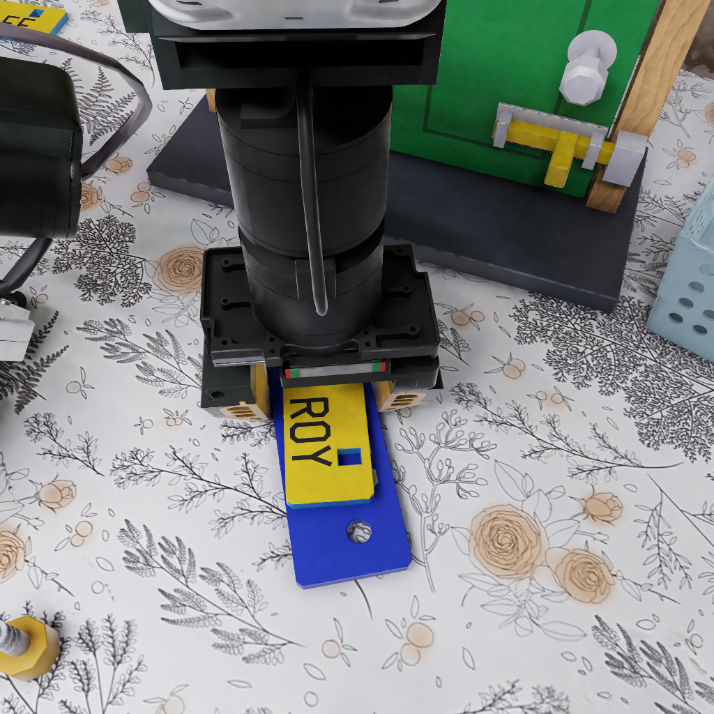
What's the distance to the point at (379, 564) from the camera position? 33.9 centimeters
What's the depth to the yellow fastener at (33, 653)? 30.5 centimeters
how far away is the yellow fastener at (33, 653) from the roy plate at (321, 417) 17.3 centimeters
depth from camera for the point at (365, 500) 35.2 centimeters
